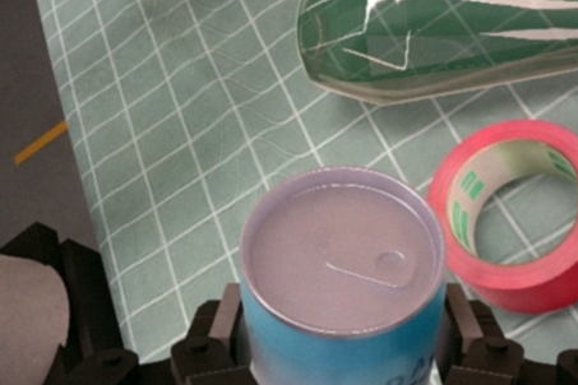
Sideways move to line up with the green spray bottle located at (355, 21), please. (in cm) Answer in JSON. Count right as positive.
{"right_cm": 1.3}
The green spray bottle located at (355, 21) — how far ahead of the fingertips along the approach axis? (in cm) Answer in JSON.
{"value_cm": 27.8}
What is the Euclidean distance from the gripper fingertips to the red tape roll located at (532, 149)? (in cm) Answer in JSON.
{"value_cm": 25.9}
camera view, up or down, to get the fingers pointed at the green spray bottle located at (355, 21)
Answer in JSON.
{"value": "up"}
